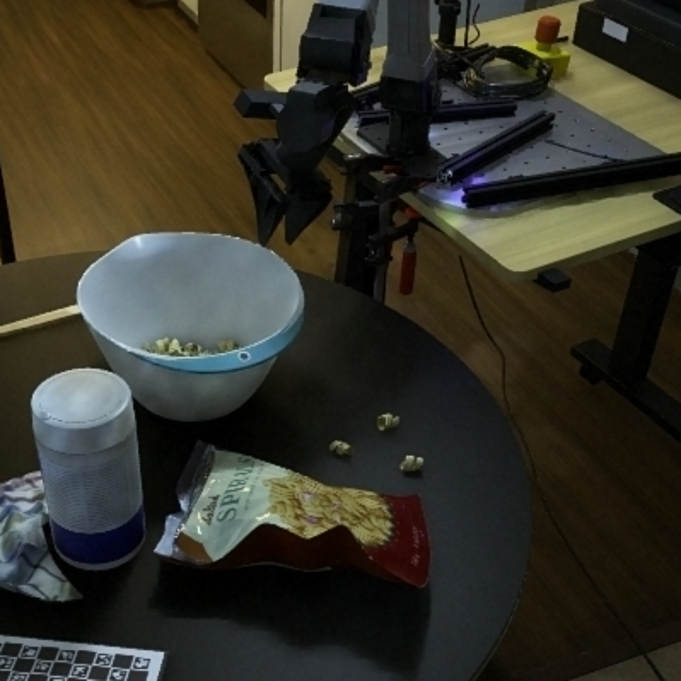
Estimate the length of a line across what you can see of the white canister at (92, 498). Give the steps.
Actual size ≈ 10.5 cm
Endpoints: (46, 504), (141, 493)
Apparent size = √((141 − 46)² + (504 − 493)²) = 96 px
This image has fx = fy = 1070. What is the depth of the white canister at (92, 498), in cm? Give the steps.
Distance = focal length × actual size / apparent size = 1070 × 10.5 / 96 = 117.0 cm
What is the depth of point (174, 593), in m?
1.20
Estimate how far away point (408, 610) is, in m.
1.17
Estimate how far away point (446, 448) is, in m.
1.37
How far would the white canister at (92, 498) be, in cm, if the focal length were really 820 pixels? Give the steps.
Distance = focal length × actual size / apparent size = 820 × 10.5 / 96 = 89.7 cm
